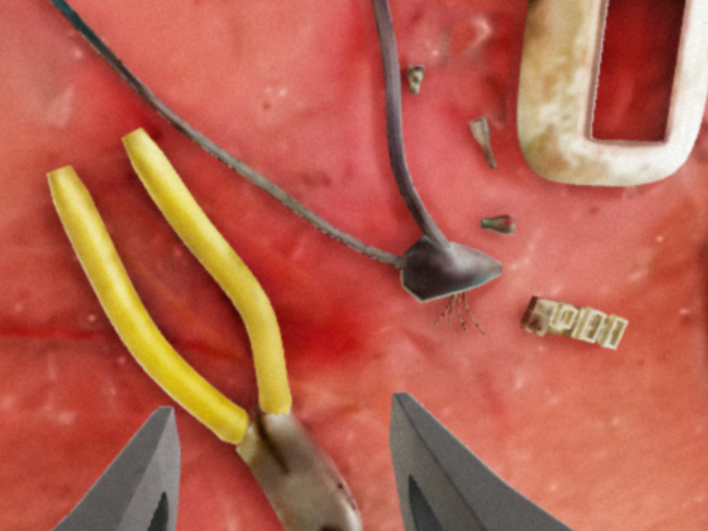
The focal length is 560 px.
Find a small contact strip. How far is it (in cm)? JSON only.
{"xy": [611, 333], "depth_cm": 20.3}
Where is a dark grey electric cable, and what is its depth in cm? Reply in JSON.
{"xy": [423, 260], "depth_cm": 19.0}
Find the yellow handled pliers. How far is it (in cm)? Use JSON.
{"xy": [299, 500], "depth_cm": 19.8}
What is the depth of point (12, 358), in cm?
18.9
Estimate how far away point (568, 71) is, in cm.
17.6
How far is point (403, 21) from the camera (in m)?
0.183
